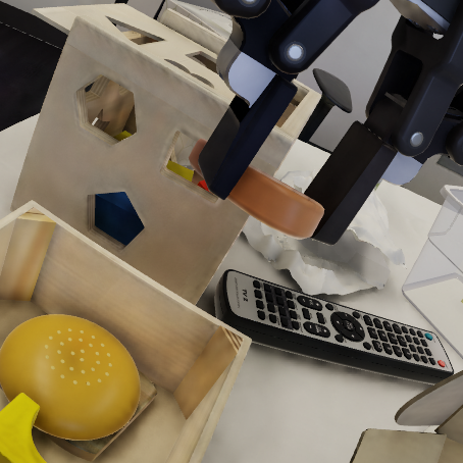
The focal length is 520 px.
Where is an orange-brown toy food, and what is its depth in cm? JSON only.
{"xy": [297, 208], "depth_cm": 13.1}
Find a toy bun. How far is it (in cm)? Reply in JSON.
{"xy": [80, 388], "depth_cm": 20.7}
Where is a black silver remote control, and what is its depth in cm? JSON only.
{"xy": [284, 311], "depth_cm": 34.3}
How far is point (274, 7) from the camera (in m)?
0.127
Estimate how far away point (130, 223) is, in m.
0.335
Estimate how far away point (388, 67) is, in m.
0.158
